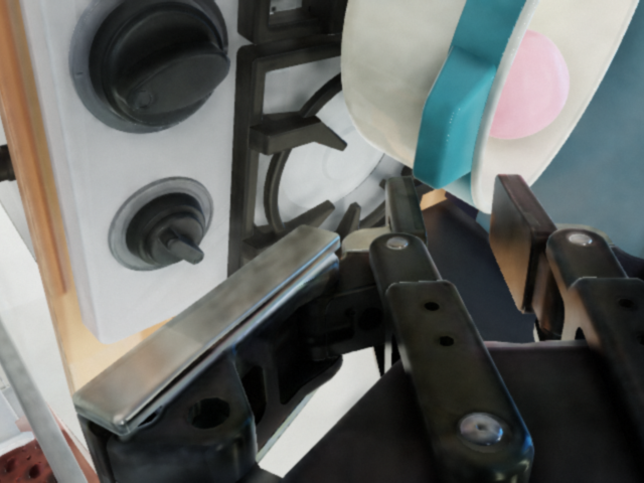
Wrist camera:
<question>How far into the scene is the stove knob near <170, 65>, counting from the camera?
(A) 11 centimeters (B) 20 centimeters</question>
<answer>(B)</answer>
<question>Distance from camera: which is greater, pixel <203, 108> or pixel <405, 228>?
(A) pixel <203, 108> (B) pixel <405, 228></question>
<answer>(A)</answer>
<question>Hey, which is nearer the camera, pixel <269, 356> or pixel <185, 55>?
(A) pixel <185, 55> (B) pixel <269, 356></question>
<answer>(B)</answer>
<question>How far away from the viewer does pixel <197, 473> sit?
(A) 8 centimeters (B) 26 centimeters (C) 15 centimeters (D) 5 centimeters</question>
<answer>(A)</answer>
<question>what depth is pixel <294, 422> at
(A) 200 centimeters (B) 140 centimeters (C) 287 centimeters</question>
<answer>(A)</answer>
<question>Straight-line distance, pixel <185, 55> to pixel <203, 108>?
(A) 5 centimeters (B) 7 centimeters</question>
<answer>(A)</answer>
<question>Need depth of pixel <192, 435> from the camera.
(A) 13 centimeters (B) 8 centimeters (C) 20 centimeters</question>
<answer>(B)</answer>
